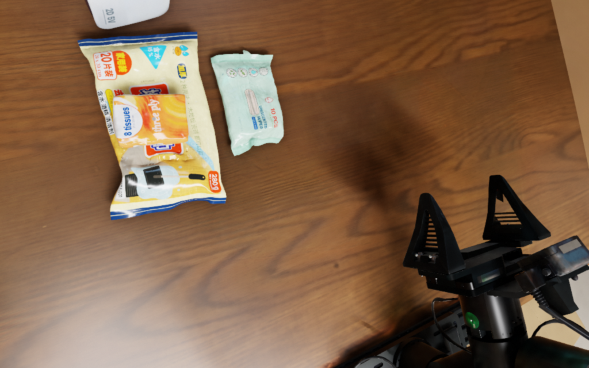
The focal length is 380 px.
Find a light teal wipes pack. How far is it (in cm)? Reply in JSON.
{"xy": [253, 106], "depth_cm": 49.6}
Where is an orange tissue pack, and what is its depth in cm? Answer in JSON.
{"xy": [144, 121], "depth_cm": 40.5}
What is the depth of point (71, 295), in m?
0.430
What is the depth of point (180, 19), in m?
0.492
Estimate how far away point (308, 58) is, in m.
0.556
